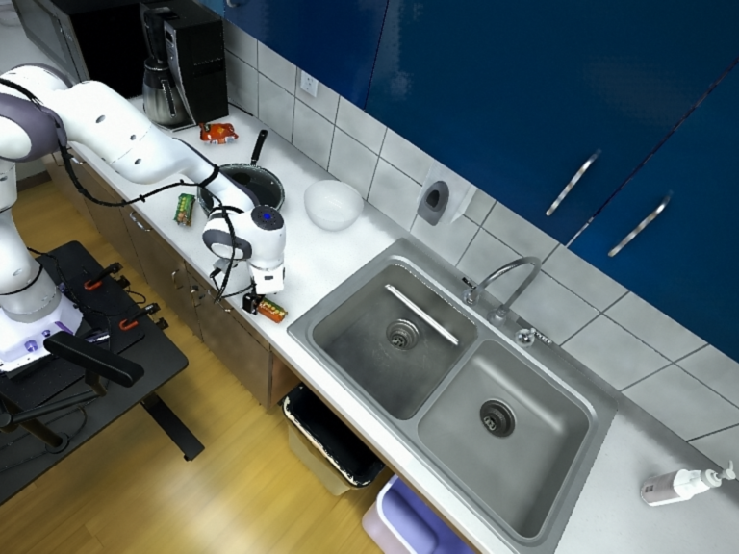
Query: Set the gripper width for the translucent white bowl at (336, 211): how wide is it?
(1) 0.10 meters
(2) 0.20 meters
Result: 2
Query: Which one is more distant from the lens: the cabinet door at (243, 364) or the low cabinet door at (121, 242)?
(1) the low cabinet door
(2) the cabinet door
Result: 1
Query: Camera distance of the soap bottle?
(1) 0.47 meters
(2) 0.24 meters
(3) 0.94 meters
(4) 0.12 meters
Result: 3
